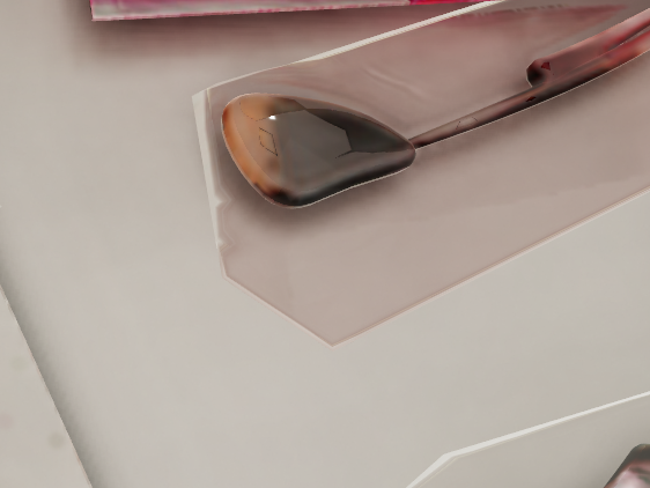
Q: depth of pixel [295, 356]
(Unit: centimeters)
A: about 26.5 centimeters
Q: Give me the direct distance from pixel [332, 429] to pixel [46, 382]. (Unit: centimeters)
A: about 4.8 centimeters
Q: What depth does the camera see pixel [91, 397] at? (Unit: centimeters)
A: about 25.2 centimeters
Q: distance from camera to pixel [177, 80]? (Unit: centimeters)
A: about 27.6 centimeters
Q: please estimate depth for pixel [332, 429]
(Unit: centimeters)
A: about 26.3 centimeters
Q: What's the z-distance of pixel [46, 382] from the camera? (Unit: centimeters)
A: about 25.0 centimeters
